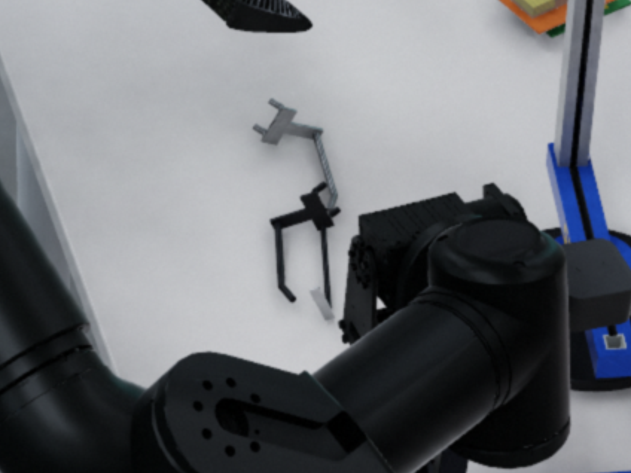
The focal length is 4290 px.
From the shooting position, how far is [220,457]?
2147 millimetres

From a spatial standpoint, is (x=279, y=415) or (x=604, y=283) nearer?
(x=279, y=415)

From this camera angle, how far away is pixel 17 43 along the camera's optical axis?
3.014 meters

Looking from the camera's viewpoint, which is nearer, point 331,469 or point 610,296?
point 331,469

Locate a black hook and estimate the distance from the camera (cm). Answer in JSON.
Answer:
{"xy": [314, 208], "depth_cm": 286.6}

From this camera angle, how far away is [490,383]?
231.9 cm

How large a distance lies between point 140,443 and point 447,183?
2.606ft

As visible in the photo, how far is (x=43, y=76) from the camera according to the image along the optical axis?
298.9 centimetres

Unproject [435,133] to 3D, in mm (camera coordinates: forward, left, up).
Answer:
(2959, -83, 71)

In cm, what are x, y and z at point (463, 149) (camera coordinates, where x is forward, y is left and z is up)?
(294.7, -10.2, 6.0)

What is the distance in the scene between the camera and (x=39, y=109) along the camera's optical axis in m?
2.963

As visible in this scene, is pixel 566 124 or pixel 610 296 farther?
pixel 566 124

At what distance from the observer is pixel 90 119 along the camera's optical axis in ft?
9.700

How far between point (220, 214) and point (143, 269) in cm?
7.6

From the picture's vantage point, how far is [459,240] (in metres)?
2.352

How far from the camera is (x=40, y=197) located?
328.4 cm

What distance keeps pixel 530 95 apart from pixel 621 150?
0.082 metres

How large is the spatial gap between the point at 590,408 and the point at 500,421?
0.403m
